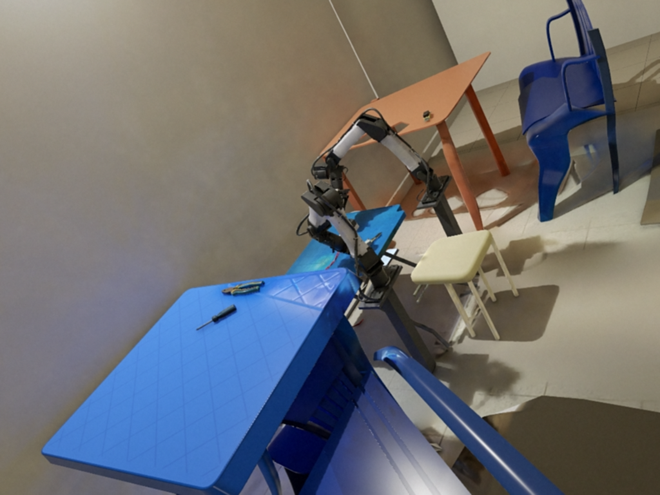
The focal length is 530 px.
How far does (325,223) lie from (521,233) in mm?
1127

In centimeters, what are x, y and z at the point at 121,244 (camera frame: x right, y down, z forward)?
(-81.9, -1.1, 208.9)

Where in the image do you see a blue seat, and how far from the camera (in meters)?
(550, 117), 2.579 meters

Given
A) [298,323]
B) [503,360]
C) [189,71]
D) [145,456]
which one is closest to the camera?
[145,456]

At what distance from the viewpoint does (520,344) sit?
206.1 cm

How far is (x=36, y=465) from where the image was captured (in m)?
1.764

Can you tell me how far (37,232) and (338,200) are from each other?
1.058 metres

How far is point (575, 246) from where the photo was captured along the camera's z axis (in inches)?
93.46

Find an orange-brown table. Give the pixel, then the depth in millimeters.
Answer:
[450, 87], 2835 millimeters

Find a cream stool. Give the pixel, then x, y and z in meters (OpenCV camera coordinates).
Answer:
[445, 252], at (0.472, 0.020, 2.171)

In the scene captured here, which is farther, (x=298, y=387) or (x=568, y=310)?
(x=568, y=310)

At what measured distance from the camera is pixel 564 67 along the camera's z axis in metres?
2.370

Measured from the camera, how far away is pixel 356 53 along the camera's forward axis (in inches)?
137.49

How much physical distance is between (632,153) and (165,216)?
234.1cm

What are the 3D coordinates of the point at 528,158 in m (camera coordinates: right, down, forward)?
(1.219, -0.549, 3.270)

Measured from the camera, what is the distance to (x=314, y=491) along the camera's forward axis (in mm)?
1298

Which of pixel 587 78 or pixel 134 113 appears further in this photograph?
pixel 587 78

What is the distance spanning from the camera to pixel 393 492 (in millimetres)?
1184

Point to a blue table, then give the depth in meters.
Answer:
(198, 401), 1.500 meters

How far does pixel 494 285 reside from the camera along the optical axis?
243.1 centimetres

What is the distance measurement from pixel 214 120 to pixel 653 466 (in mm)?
2147
